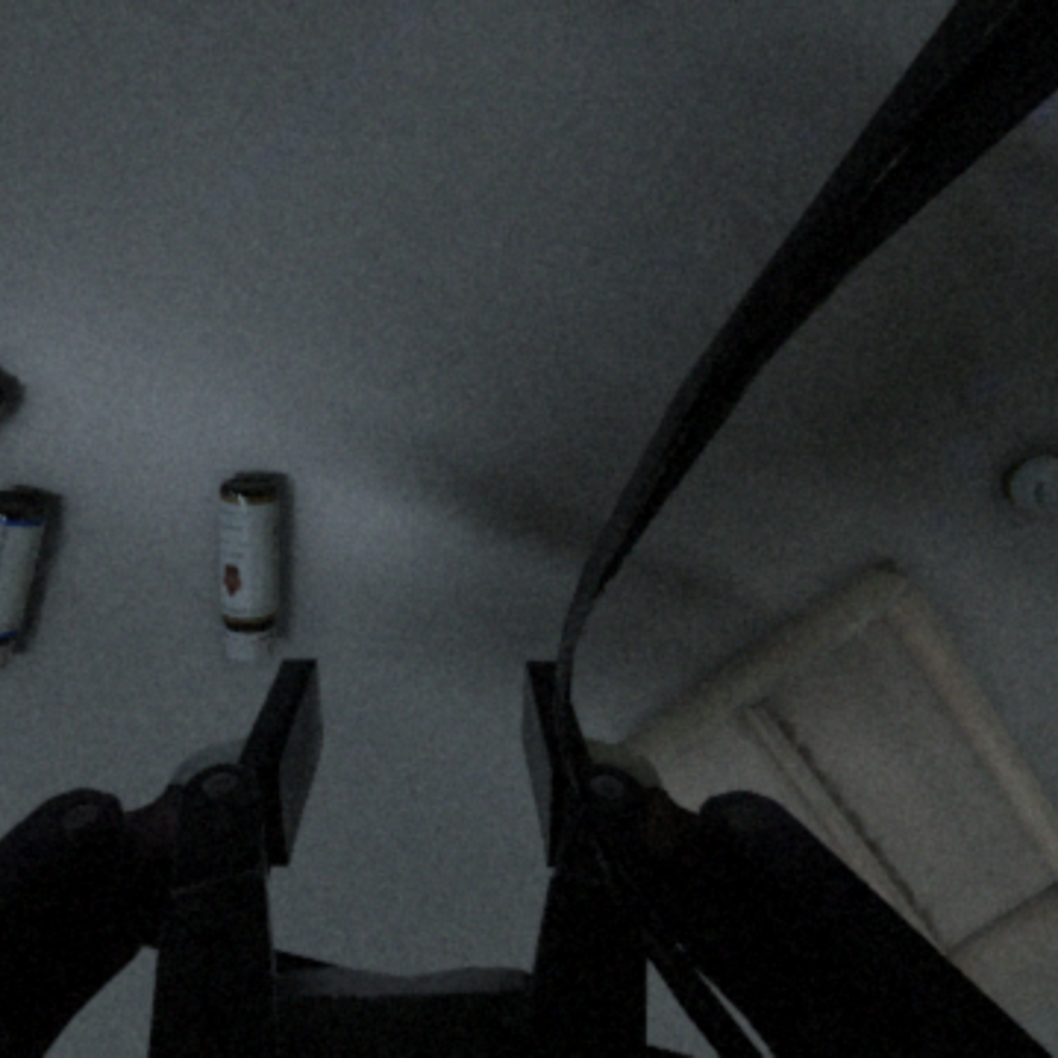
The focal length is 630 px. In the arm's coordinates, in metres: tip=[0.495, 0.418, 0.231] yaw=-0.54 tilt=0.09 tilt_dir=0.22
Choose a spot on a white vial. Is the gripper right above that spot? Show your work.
White vial: at (257, 542)
Spot straight below the gripper: (410, 529)
Offset right in the picture ≈ -0.064 m
Offset up in the picture ≈ 0.002 m
Picture right, in the arm's axes = (cos(yaw), sin(yaw)) = (cos(-0.54), sin(-0.54)) = (0.858, -0.514)
Picture up, in the arm's axes = (-sin(yaw), cos(yaw)) = (0.514, 0.858)
Move = offset right × picture right + offset up × picture up = -0.064 × (0.858, -0.514) + 0.002 × (0.514, 0.858) = (-0.054, 0.035) m
Goal = tip + move = (0.495, 0.418) + (-0.054, 0.035) = (0.441, 0.453) m
Distance to move = √((-0.054)² + 0.035²) = 0.064 m
Lined up (within 0.02 m)? 0.064 ≥ 0.02, so no
